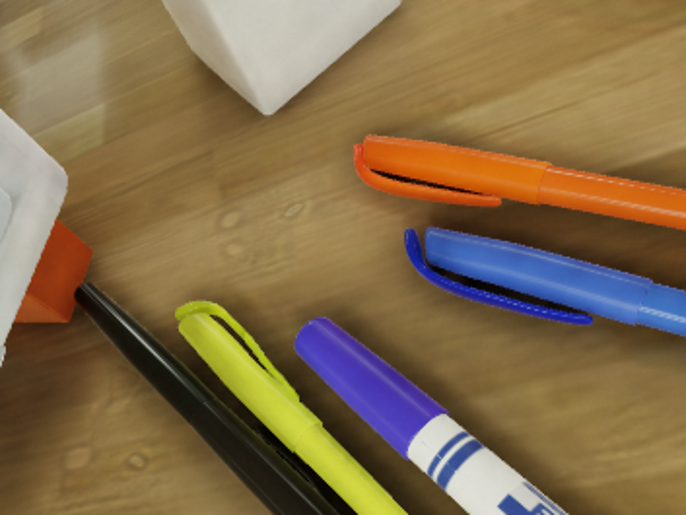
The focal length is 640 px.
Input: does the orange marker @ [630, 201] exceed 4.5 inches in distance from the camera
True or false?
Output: true
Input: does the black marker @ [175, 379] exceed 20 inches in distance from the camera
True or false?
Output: false
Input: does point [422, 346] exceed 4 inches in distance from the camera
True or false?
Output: true
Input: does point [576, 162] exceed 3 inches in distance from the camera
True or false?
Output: true
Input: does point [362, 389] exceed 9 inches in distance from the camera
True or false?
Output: false
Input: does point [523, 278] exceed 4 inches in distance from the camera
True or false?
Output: true
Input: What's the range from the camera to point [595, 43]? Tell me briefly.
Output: Along the camera's viewing axis, point [595, 43] is 8.7 inches out.
